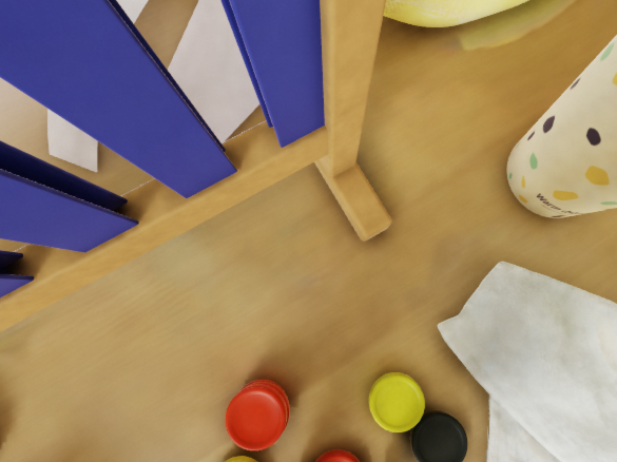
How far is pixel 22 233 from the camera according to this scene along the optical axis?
0.096 meters

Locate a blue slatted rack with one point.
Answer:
(284, 30)

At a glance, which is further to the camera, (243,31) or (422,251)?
(422,251)

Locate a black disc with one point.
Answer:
(435,430)

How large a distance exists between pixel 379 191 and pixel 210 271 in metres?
0.117

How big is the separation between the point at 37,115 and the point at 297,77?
0.210 meters

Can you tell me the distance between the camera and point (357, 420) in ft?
0.498

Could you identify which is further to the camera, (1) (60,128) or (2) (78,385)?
(1) (60,128)

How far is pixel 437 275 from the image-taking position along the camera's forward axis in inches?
6.55

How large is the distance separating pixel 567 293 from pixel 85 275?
0.231 m

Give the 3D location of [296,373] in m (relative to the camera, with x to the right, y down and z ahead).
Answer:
(-0.006, 0.086, 0.161)

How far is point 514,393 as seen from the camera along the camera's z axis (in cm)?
13.4

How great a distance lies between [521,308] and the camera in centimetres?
13.3

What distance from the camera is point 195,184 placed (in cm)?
11.7

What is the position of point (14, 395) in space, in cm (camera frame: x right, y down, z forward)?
(-16.8, 9.7, 17.3)

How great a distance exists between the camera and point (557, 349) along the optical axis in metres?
0.128

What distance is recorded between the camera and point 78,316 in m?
0.181

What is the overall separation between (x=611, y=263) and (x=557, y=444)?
0.116 meters

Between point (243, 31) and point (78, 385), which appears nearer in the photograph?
point (243, 31)
